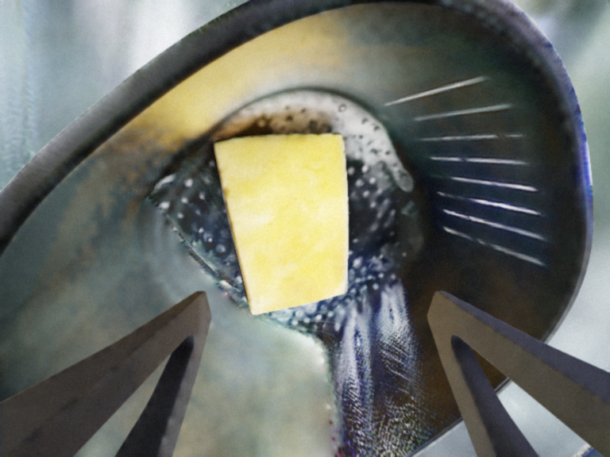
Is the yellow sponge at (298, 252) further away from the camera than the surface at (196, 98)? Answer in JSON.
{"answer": true}
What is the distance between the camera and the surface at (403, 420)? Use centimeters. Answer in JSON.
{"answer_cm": 15.2}
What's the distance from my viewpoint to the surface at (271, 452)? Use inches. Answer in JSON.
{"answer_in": 5.8}
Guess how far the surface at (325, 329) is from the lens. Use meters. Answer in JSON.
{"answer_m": 0.223}
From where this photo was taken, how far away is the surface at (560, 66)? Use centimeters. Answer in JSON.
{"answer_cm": 7.0}
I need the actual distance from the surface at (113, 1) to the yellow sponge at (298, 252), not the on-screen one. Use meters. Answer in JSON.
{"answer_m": 0.157}
